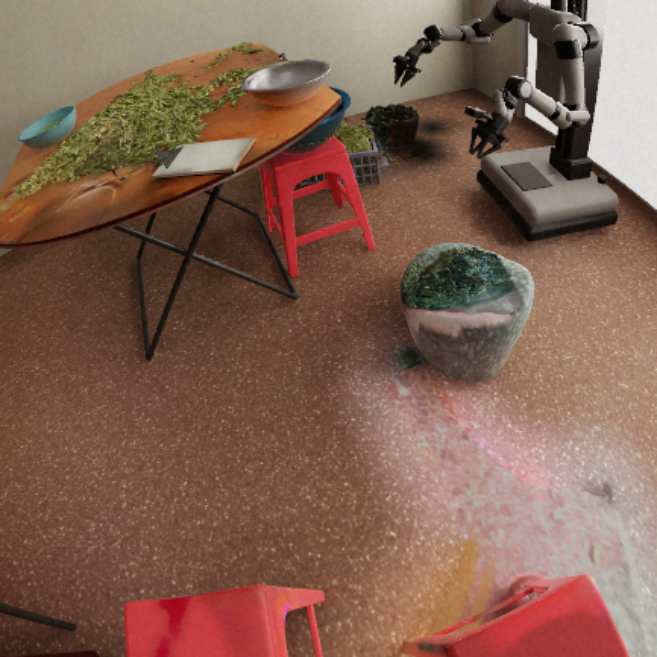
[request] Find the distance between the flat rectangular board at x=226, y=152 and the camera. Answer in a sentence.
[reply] The flat rectangular board at x=226, y=152 lies at roughly 0.99 m from the camera.
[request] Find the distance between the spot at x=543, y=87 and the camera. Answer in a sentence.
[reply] The spot at x=543, y=87 lies at roughly 1.49 m from the camera.
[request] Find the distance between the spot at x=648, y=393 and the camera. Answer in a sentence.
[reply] The spot at x=648, y=393 lies at roughly 1.28 m from the camera.
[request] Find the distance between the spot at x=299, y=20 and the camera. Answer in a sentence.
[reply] The spot at x=299, y=20 lies at roughly 2.21 m from the camera.
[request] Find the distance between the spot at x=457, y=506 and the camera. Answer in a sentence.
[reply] The spot at x=457, y=506 lies at roughly 1.17 m from the camera.
